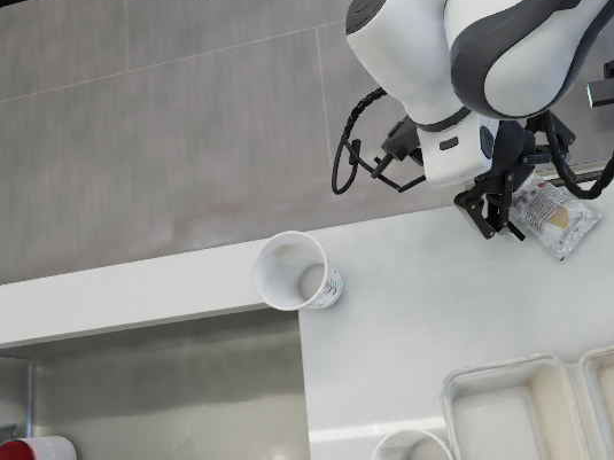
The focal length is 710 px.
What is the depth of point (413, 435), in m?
0.77
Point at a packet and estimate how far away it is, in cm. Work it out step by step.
Pixel: (549, 220)
Endpoints: (532, 232), (566, 193)
Apparent span = sqrt((566 - 532)**2 + (232 - 193)**2) = 52 px
True span ~ 6.2 cm
Depth = focal length * true span / apparent span = 710 * 6.2 / 52 = 84.7 cm
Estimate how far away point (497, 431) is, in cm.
76.9
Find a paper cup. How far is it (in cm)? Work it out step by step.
Pixel: (280, 260)
Endpoints: (252, 274), (333, 266)
Apparent span = sqrt((333 - 252)**2 + (274 - 266)**2) = 81 px
True span ~ 9.5 cm
Depth = focal length * true span / apparent span = 710 * 9.5 / 81 = 83.3 cm
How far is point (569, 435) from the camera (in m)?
0.76
